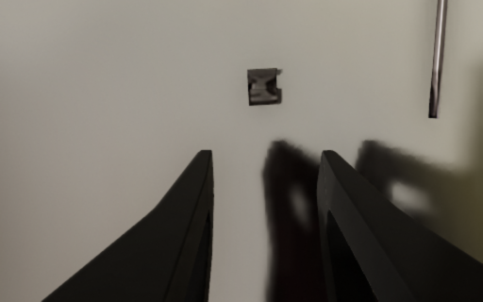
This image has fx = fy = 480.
how far ahead along the gripper direction is the spot at [250, 98]
1) 13.9 inches 2) 3.3 inches 3) 6.7 inches 4) 1.6 inches
4

Which way, and how far, should the hand shift sideways to be centered on the spot at [443, 33]?
1) left: 2.3 inches 2) right: 2.3 inches
2

fingertips—the spot at [443, 29] distance?
1) 1.9 inches 2) 3.1 inches
2

How far does the hand need to go straight ahead to be even with the spot at [443, 33]?
1) 2.0 inches 2) 3.7 inches
1

